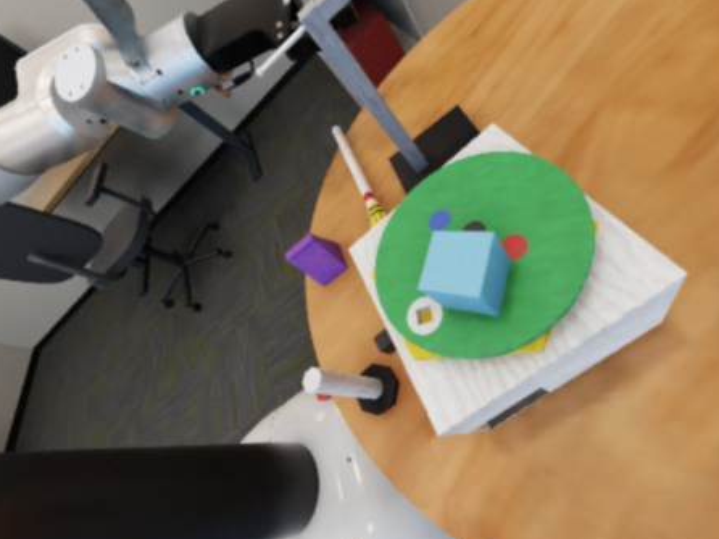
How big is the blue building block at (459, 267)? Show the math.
True size ≈ 3.8 cm
Opposite edges: (425, 261), (506, 277)
Size in pixels = √((506 - 425)² + (277 - 261)²) = 83 px
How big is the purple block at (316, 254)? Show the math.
True size ≈ 5.5 cm
Opposite edges: (299, 242), (341, 273)
Size in pixels = √((341 - 299)² + (273 - 242)²) = 52 px
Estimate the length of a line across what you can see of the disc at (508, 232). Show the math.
True size ≈ 11.6 cm
Opposite edges: (404, 337), (567, 174)
Size in pixels = √((567 - 404)² + (337 - 174)²) = 231 px
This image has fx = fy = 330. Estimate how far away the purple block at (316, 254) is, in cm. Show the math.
Distance from the camera = focal length × true size / size in pixels = 330 × 5.5 / 52 = 34.9 cm
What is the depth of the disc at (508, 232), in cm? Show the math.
Distance from the camera = focal length × true size / size in pixels = 330 × 11.6 / 231 = 16.6 cm
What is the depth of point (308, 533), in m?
0.609
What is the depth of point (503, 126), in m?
0.312
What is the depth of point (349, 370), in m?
0.305
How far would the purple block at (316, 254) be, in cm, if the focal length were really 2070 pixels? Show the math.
Distance from the camera = focal length × true size / size in pixels = 2070 × 5.5 / 52 = 218.9 cm
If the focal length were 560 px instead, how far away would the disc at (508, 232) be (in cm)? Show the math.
Distance from the camera = focal length × true size / size in pixels = 560 × 11.6 / 231 = 28.1 cm
